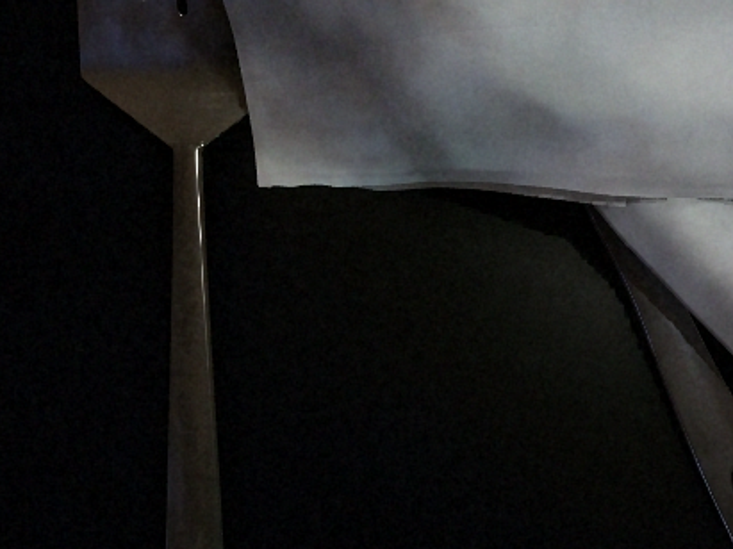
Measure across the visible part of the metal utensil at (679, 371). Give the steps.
True size ≈ 1.6 cm
Edge pixels: (661, 380), (711, 356)
Size in pixels = √((711 − 661)² + (380 − 356)²) = 55 px
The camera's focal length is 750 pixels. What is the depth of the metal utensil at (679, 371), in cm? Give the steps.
Depth = focal length × true size ÷ size in pixels = 750 × 1.6 ÷ 55 = 21.8 cm
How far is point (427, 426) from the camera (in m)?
0.22
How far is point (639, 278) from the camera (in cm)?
21.4
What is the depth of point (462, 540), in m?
0.22
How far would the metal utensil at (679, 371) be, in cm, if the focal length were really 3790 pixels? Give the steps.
Depth = focal length × true size ÷ size in pixels = 3790 × 1.6 ÷ 55 = 110.3 cm
